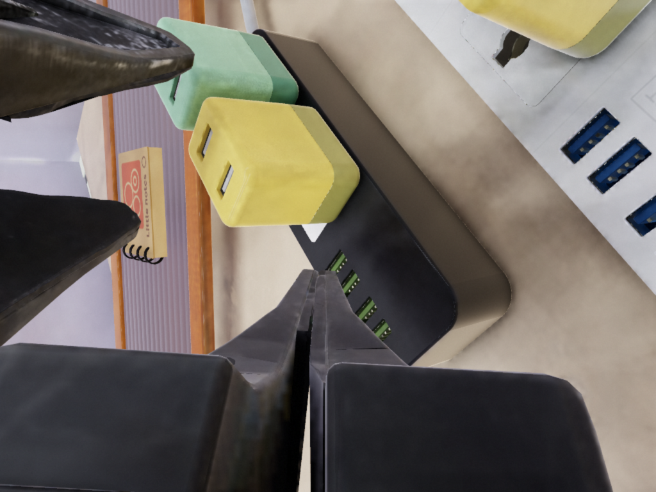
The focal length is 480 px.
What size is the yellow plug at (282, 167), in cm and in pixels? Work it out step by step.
Physical span ≈ 5.8 cm
Endpoints: (190, 158), (359, 175)
Span in the image = sqrt((359 - 190)^2 + (175 - 158)^2) = 170 px
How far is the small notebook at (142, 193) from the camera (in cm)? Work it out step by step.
Physical span ≈ 7.9 cm
Endpoints: (140, 148), (145, 261)
Span in the image = sqrt((145 - 140)^2 + (261 - 148)^2) = 113 px
Distance = focal length * physical span / span in the image = 480 * 7.9 / 113 = 33.6 cm
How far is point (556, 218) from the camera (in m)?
0.15
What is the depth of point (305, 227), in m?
0.20
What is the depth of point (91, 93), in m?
0.10
